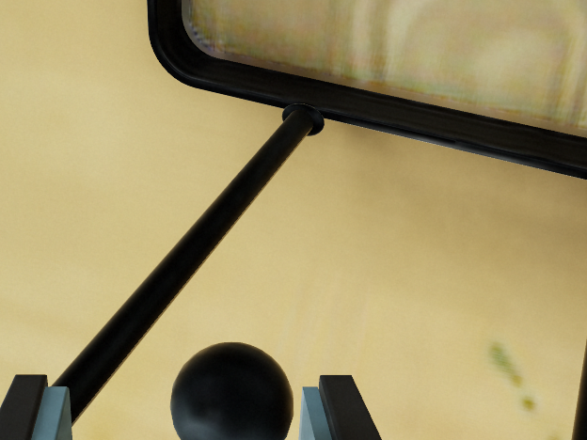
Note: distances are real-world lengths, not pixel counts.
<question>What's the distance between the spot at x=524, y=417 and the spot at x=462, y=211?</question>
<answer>about 3.7 in</answer>
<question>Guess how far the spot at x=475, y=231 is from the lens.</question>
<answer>about 11.2 in</answer>
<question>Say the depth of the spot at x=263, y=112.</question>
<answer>about 11.3 in</answer>
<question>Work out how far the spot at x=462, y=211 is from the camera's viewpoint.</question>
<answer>about 11.1 in</answer>
